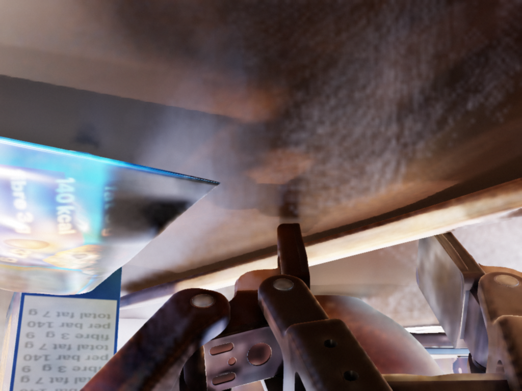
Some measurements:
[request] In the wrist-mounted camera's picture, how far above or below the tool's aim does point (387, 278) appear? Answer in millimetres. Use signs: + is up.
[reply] -58
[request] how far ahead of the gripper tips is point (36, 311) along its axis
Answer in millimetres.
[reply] 22
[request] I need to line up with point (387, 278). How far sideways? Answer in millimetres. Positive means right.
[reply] +34
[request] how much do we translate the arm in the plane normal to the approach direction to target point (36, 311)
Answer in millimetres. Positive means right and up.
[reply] -116, -37
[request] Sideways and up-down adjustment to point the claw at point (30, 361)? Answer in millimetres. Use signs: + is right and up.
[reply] -116, -51
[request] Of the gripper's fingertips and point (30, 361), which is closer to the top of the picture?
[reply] the gripper's fingertips
